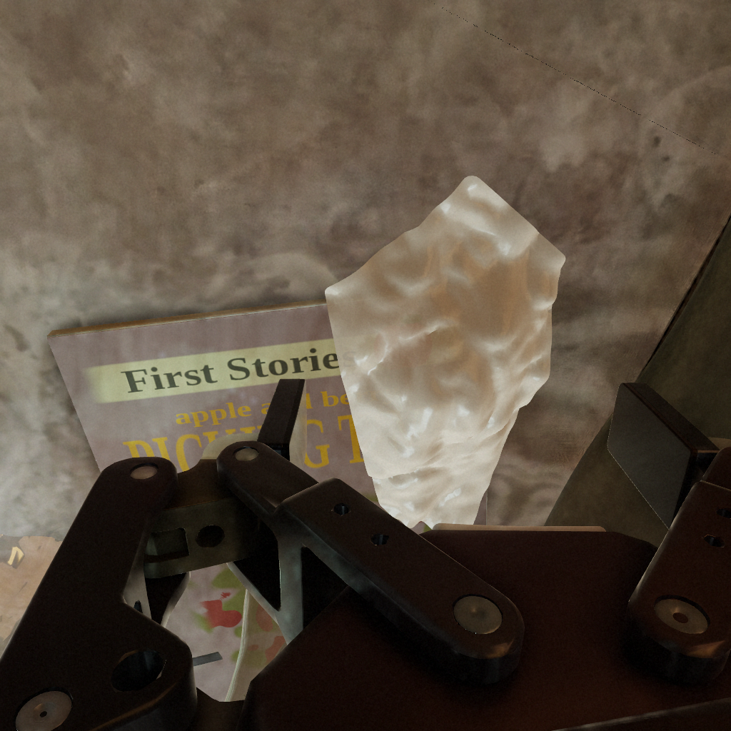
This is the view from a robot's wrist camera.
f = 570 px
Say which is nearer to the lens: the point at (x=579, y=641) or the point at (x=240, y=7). The point at (x=579, y=641).
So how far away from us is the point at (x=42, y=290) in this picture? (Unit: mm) ~190mm.
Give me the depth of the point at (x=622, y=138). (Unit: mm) ~180mm.
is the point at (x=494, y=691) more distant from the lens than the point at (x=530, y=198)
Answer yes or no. No.
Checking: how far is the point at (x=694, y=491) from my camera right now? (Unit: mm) ~96mm.
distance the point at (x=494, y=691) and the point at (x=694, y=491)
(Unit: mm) ~52mm.
